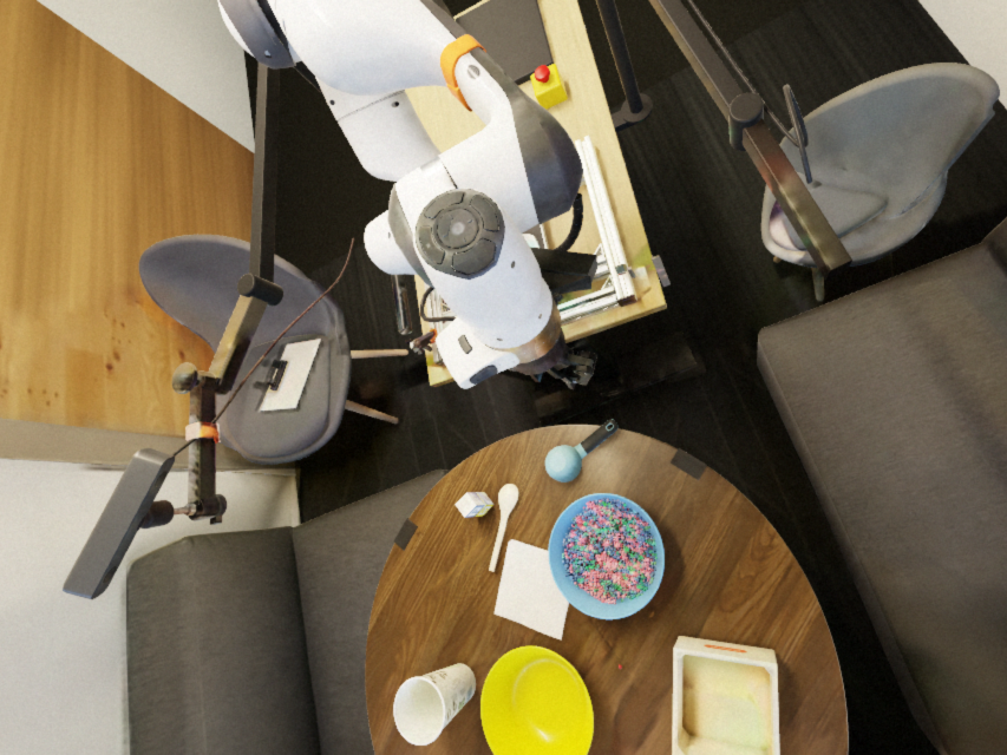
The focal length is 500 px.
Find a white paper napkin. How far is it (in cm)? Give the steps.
Position in the image: (533, 586)
Opposite edges: (527, 626), (543, 549)
Apparent size = sqrt((543 - 527)^2 + (626 - 549)^2) = 79 px
Real size: about 12.1 cm
Depth = focal length * real size / apparent size = 500 * 12.1 / 79 = 76.6 cm
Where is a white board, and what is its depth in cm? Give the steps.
Position in the image: (293, 367)
Opposite edges: (276, 410), (300, 342)
Apparent size = sqrt((300 - 276)^2 + (410 - 342)^2) = 72 px
Real size: about 26.6 cm
Depth = focal length * real size / apparent size = 500 * 26.6 / 72 = 184.7 cm
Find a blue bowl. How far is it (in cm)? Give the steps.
Position in the image: (556, 550)
Opposite edges: (606, 493), (606, 619)
Apparent size = 619 - 493 = 126 px
Real size: about 17.6 cm
Depth = focal length * real size / apparent size = 500 * 17.6 / 126 = 69.8 cm
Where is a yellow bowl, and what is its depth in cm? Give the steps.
Position in the image: (525, 694)
Opposite edges: (480, 700), (591, 700)
Apparent size = 591 - 480 = 111 px
Real size: about 16.5 cm
Depth = focal length * real size / apparent size = 500 * 16.5 / 111 = 74.3 cm
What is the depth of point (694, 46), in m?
0.550
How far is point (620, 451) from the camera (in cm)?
82.0
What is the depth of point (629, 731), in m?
0.731
